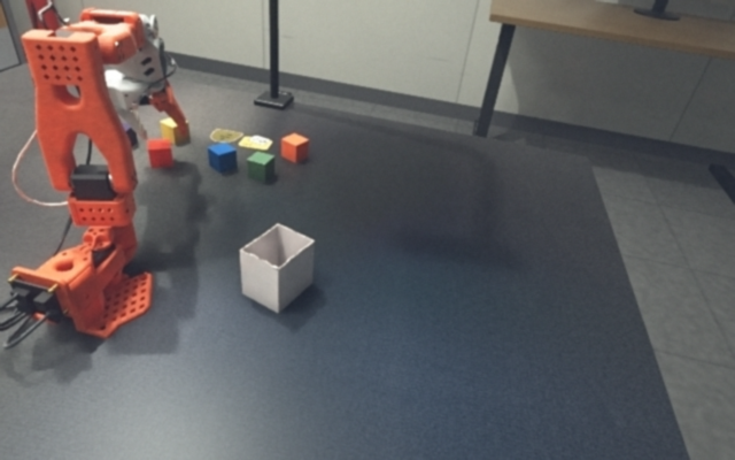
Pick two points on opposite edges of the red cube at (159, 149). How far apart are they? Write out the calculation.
Real size ~ 4.1 cm
Edges: (158, 139), (162, 167)
Size in pixels = sqrt((162 - 158)**2 + (167 - 139)**2) = 28 px
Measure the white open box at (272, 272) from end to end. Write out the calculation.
Real size ~ 8.1 cm
Edges: (258, 302), (293, 231)
Size in pixels = sqrt((293 - 258)**2 + (302 - 231)**2) = 79 px
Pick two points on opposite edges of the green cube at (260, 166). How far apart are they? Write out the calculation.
Real size ~ 4.3 cm
Edges: (260, 151), (260, 181)
Size in pixels = 181 - 151 = 30 px
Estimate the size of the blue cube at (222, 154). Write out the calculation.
Real size ~ 4.3 cm
Edges: (221, 143), (224, 172)
Size in pixels = sqrt((224 - 221)**2 + (172 - 143)**2) = 29 px
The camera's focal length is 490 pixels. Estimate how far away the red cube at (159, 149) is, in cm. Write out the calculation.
Distance = focal length * real size / size in pixels = 490 * 4.1 / 28 = 71.7 cm
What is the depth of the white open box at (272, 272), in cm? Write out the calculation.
Distance = focal length * real size / size in pixels = 490 * 8.1 / 79 = 50.2 cm
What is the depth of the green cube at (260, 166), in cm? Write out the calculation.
Distance = focal length * real size / size in pixels = 490 * 4.3 / 30 = 70.2 cm
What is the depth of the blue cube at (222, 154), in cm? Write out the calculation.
Distance = focal length * real size / size in pixels = 490 * 4.3 / 29 = 72.7 cm
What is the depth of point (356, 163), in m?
0.765
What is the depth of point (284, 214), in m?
0.633
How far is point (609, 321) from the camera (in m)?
0.531
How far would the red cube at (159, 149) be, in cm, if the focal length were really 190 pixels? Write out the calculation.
Distance = focal length * real size / size in pixels = 190 * 4.1 / 28 = 27.8 cm
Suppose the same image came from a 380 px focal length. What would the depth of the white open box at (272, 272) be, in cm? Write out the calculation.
Distance = focal length * real size / size in pixels = 380 * 8.1 / 79 = 39.0 cm
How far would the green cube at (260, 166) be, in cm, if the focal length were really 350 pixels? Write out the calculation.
Distance = focal length * real size / size in pixels = 350 * 4.3 / 30 = 50.2 cm
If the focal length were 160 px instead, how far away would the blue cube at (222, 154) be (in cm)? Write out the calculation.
Distance = focal length * real size / size in pixels = 160 * 4.3 / 29 = 23.7 cm
